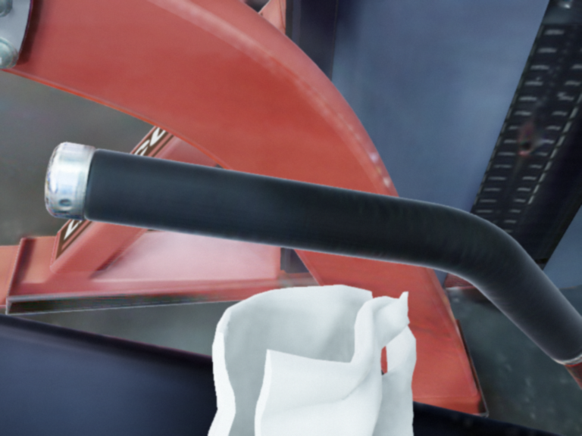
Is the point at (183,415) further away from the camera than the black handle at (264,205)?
No.
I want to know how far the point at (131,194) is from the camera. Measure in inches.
About 11.2 inches.
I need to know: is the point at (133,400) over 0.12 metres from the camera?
Yes.
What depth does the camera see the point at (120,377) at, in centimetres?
About 25.5 centimetres.
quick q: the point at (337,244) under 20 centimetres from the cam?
No.
